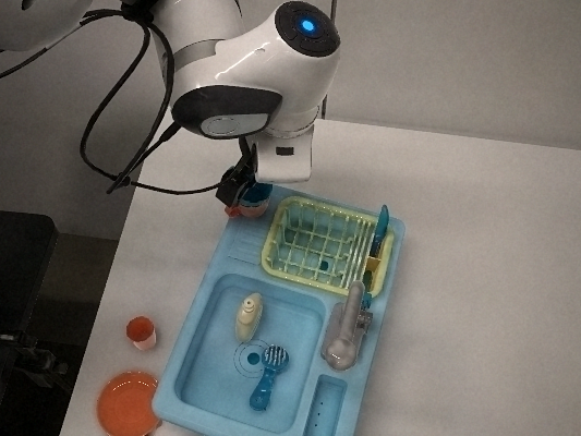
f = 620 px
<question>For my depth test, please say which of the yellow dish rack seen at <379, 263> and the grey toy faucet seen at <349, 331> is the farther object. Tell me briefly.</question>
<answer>The yellow dish rack is more distant.</answer>
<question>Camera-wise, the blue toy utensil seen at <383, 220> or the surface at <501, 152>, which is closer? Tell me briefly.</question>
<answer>It looks like the blue toy utensil seen at <383, 220> is nearer.</answer>
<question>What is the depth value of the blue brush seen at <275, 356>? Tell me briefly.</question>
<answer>The depth is 0.874 m.</answer>
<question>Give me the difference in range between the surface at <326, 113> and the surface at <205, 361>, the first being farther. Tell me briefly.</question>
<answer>0.281 m behind.</answer>
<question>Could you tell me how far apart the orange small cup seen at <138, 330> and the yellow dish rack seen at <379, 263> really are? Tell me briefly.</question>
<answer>I'd say 0.382 m.</answer>
